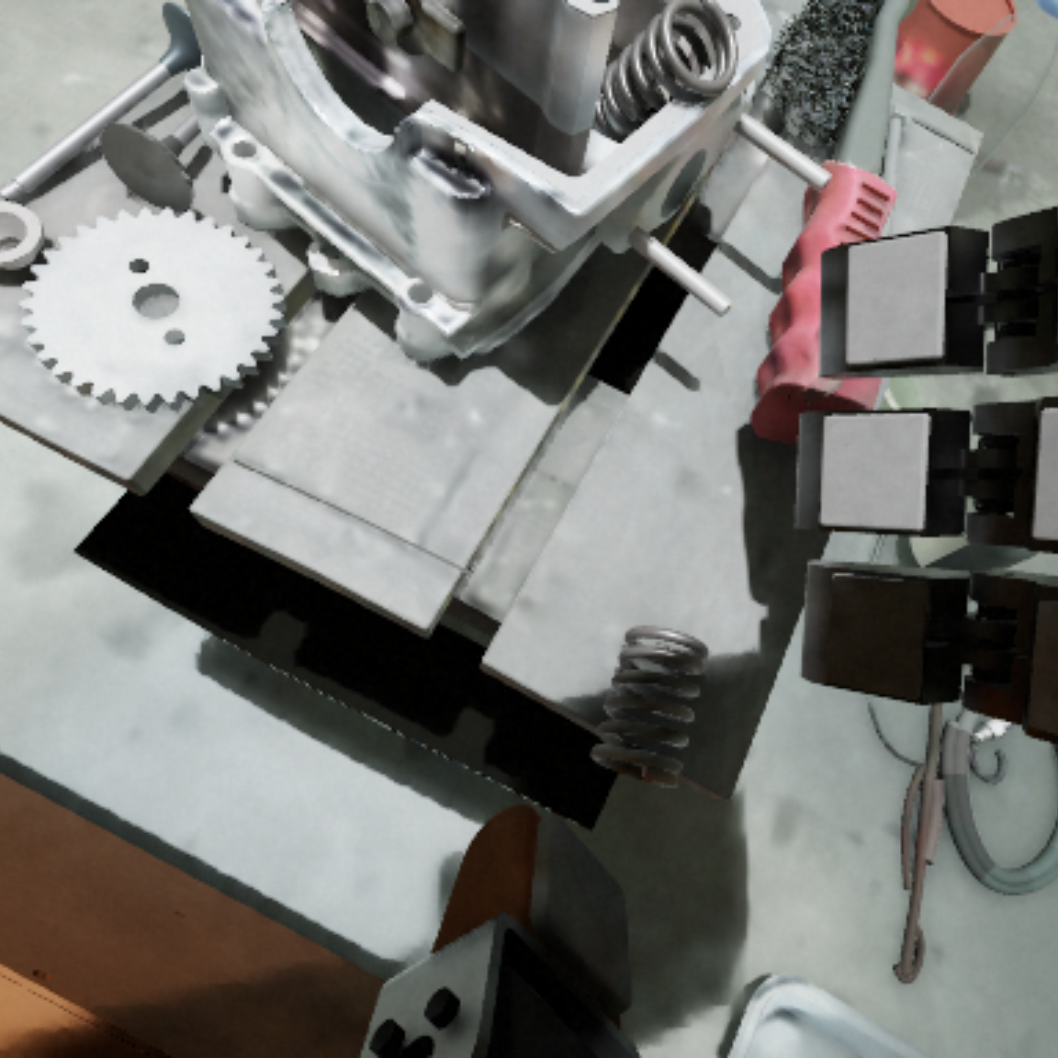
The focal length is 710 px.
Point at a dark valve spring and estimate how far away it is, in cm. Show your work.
Position in the image: (706, 92)
Edge pixels: (633, 41), (694, 101)
Span in pixels = sqrt((694 - 633)**2 + (101 - 41)**2) = 86 px
True span ~ 2.2 cm
Depth = focal length * true span / span in pixels = 710 * 2.2 / 86 = 18.2 cm
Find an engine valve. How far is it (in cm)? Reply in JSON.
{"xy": [185, 53], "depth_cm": 22.2}
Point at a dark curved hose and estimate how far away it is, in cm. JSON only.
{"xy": [973, 852], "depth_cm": 52.6}
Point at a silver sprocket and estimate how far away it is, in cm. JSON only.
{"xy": [81, 326], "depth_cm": 19.4}
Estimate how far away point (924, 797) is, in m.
0.537
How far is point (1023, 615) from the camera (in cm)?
14.9
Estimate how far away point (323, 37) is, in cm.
19.3
